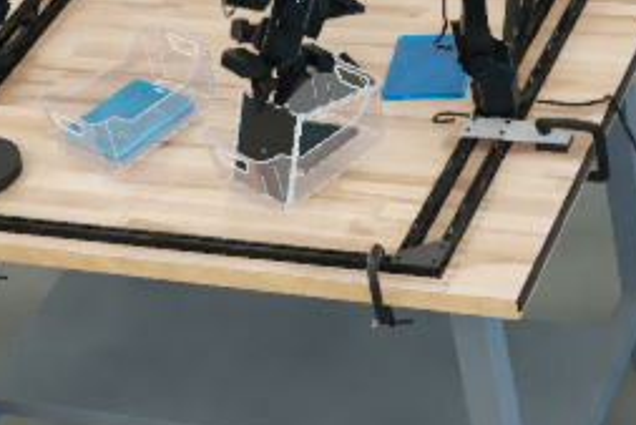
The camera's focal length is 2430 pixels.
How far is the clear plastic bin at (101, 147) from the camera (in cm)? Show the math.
Actual size: about 28.8 cm
Edge pixels: (59, 148), (208, 46)
Apparent size = sqrt((208 - 59)^2 + (148 - 46)^2) = 181 px
Depth = focal length * actual size / apparent size = 2430 * 28.8 / 181 = 386.7 cm
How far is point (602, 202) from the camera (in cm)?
475.9
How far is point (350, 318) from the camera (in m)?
4.289
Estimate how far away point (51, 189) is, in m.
3.816
